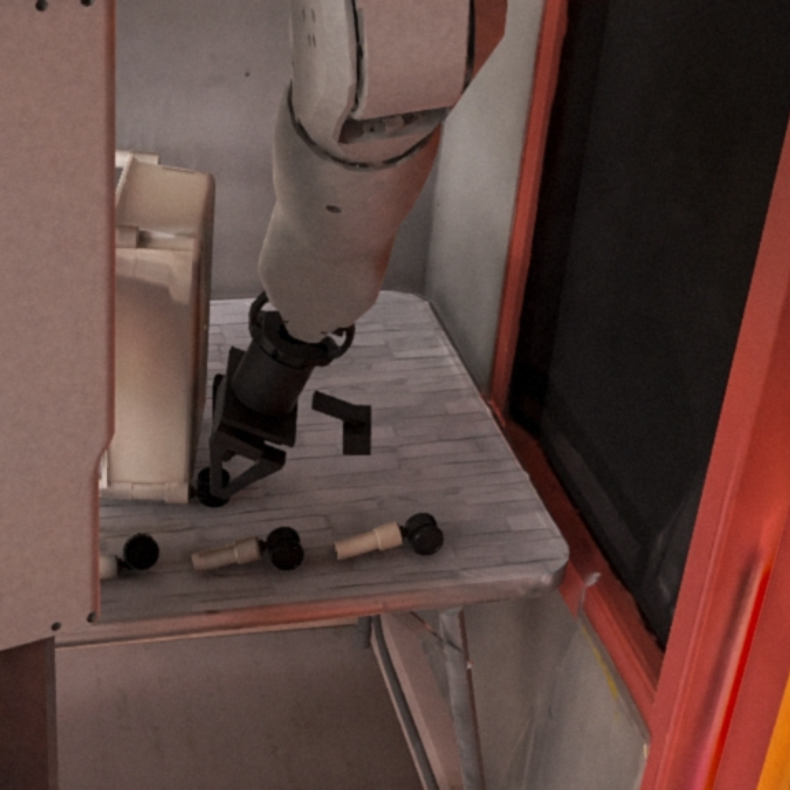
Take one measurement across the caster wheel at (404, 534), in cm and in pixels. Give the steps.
Real span: about 8.1 cm
Edge pixels: (347, 537), (442, 533)
Apparent span = sqrt((442 - 347)^2 + (537 - 533)^2) = 95 px
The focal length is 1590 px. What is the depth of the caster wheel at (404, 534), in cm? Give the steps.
Depth = focal length * real span / apparent span = 1590 * 8.1 / 95 = 135.6 cm
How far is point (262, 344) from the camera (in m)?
1.293
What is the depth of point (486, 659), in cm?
166.4
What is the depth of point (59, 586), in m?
0.907
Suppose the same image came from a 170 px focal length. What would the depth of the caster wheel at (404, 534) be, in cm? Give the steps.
Depth = focal length * real span / apparent span = 170 * 8.1 / 95 = 14.5 cm
